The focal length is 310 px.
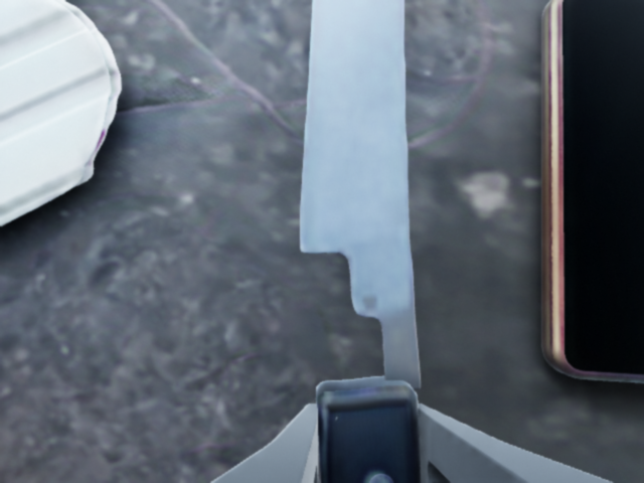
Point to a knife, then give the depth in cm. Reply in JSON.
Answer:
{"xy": [372, 225], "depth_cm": 9.1}

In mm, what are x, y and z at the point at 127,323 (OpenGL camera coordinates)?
(-89, -37, -142)

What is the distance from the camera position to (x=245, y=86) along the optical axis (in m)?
0.151

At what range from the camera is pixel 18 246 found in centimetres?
14.5

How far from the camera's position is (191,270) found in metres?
0.144

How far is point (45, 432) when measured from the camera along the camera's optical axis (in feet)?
0.454

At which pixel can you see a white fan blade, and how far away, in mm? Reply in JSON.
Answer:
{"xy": [114, 70], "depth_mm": 145}

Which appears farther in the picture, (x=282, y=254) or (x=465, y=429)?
(x=282, y=254)

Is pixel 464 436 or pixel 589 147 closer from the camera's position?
pixel 464 436

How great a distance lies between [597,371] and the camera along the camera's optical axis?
0.128 meters

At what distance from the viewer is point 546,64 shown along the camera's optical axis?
0.144 meters

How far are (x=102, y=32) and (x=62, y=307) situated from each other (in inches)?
5.28

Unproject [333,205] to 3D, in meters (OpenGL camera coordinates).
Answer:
(0.003, 0.011, -0.092)

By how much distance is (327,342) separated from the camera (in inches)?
5.52

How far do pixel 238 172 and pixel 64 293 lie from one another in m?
0.097

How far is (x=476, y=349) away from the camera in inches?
5.49

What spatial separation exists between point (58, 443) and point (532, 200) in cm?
24.0

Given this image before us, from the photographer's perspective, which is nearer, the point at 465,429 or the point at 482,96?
the point at 465,429

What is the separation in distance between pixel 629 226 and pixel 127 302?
0.732ft
